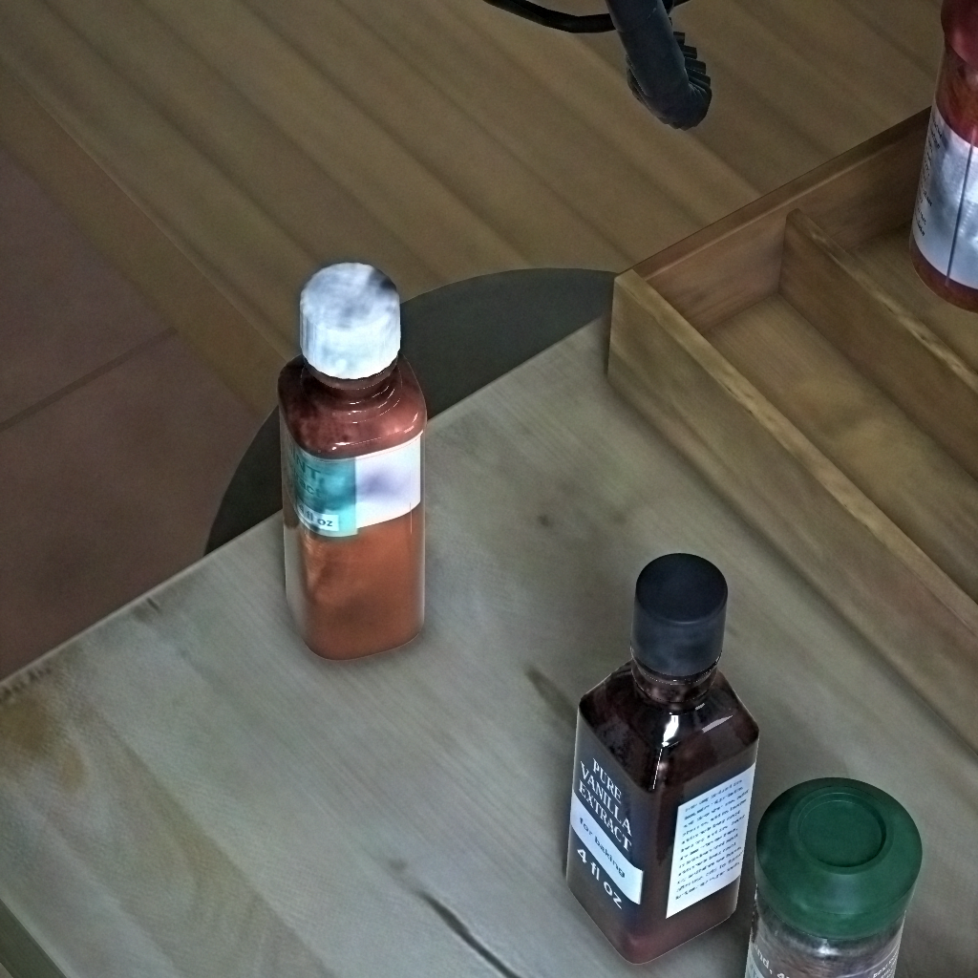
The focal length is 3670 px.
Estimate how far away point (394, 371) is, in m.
1.059
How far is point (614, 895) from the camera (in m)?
1.045
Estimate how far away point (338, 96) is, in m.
2.595
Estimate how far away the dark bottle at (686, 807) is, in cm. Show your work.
Actual size ≈ 5.0 cm
Endpoints: (572, 796), (748, 814)
Size in pixels = √((748 - 572)² + (814 - 796)²) = 177 px
Depth = focal length · actual size / size in pixels = 3670 · 5.0 / 177 = 103.7 cm
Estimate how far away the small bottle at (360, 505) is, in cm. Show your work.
Actual size ≈ 4.4 cm
Endpoints: (282, 509), (424, 502)
Size in pixels = √((424 - 282)² + (509 - 502)²) = 142 px
Depth = focal length · actual size / size in pixels = 3670 · 4.4 / 142 = 113.7 cm
